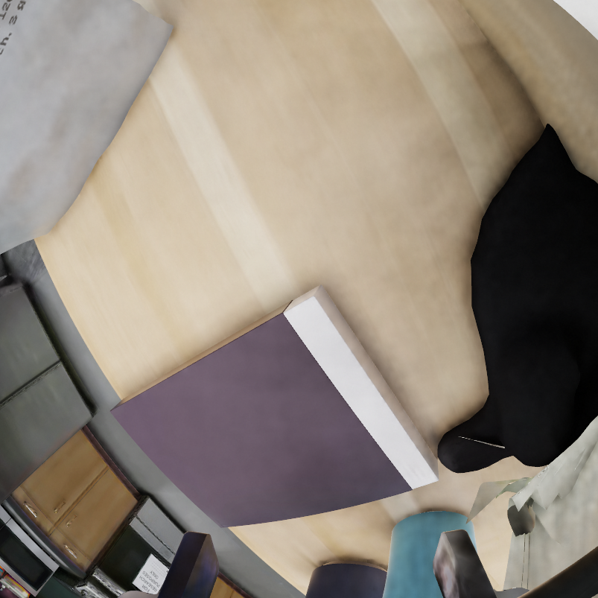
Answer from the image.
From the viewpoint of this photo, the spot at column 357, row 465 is 20.5 cm away.
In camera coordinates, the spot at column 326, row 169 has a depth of 16.9 cm.
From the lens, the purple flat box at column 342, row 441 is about 20.1 cm away.
